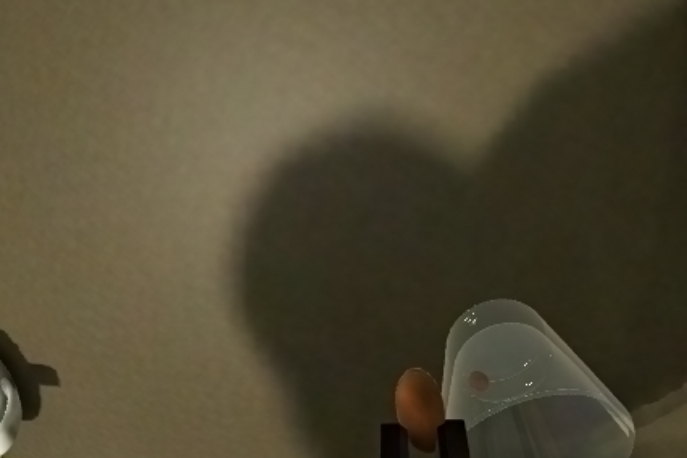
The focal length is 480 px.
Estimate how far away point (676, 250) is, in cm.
21.5
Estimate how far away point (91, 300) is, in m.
0.217
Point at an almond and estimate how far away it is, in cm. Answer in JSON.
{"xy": [423, 402], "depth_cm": 10.7}
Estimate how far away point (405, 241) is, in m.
0.209
